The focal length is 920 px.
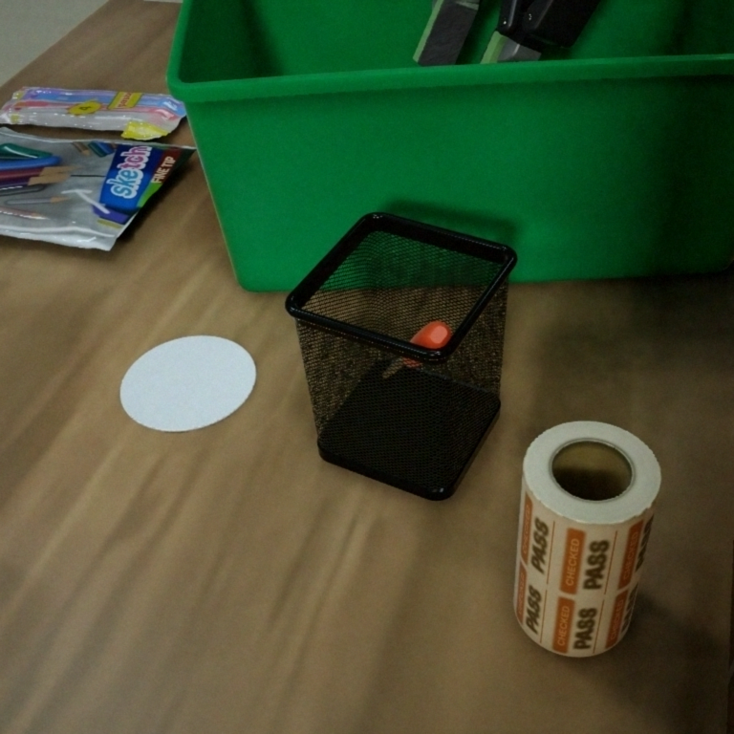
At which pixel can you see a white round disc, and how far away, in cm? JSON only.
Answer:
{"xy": [172, 370], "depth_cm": 50.3}

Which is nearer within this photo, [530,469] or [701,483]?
[530,469]

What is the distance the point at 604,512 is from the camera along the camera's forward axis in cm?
31.0

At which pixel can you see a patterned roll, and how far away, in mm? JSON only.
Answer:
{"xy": [594, 572], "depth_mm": 325}

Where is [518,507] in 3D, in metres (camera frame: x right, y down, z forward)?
(0.069, 0.064, 0.422)

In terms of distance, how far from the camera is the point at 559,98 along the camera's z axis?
17.62 inches

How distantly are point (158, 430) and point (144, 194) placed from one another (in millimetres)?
204

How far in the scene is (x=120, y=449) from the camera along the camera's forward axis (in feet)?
1.526

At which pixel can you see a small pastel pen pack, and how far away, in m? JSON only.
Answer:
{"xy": [123, 116], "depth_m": 0.702}

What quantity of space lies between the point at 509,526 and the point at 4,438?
0.857ft

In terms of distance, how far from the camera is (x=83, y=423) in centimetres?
48.0

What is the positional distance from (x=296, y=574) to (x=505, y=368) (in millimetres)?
162

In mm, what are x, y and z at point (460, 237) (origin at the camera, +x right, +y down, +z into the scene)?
(41, -57, 410)

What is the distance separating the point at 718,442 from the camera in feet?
1.450

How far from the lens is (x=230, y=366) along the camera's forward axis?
0.502 metres

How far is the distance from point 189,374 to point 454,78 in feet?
0.676

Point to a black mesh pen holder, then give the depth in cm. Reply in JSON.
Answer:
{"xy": [362, 453], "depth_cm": 44.9}

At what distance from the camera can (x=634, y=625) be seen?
14.74 inches

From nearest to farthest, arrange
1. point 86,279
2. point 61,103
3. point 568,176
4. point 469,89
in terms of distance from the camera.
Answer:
point 469,89, point 568,176, point 86,279, point 61,103

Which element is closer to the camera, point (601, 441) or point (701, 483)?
point (601, 441)

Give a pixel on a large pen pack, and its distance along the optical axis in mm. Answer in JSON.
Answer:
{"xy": [57, 180], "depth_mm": 620}

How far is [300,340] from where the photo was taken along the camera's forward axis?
0.396 meters
